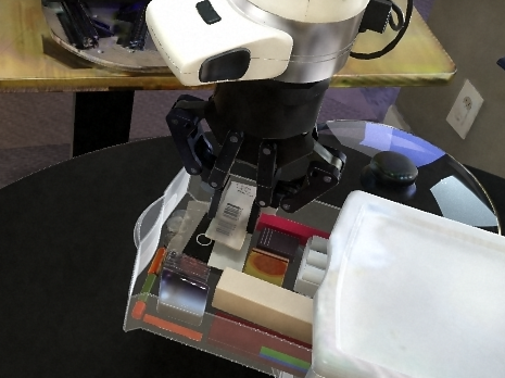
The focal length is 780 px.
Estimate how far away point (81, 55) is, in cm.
102.9
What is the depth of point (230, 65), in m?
0.46
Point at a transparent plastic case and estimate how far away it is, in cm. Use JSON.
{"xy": [201, 269], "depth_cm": 62.4}
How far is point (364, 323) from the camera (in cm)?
55.7
